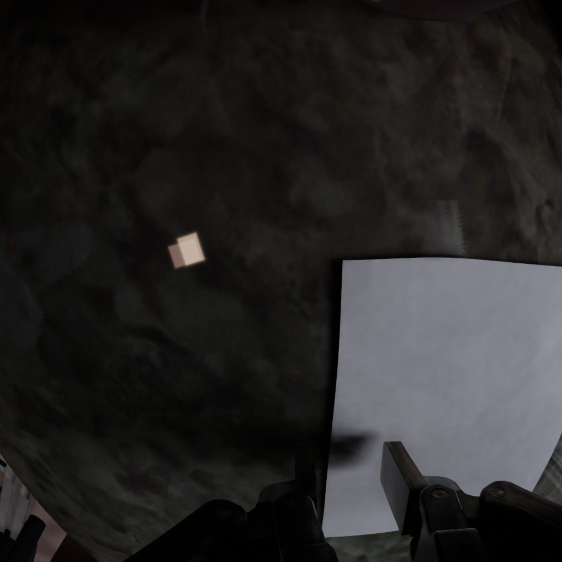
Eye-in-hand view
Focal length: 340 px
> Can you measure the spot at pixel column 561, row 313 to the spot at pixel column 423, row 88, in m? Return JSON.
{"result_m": 0.119}
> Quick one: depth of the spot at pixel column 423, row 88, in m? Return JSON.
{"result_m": 0.099}
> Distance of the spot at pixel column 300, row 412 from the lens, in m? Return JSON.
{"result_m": 0.129}
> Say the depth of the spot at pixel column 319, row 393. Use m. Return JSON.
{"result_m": 0.127}
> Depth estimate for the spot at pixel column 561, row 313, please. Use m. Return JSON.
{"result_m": 0.119}
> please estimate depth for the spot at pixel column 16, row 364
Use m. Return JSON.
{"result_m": 0.121}
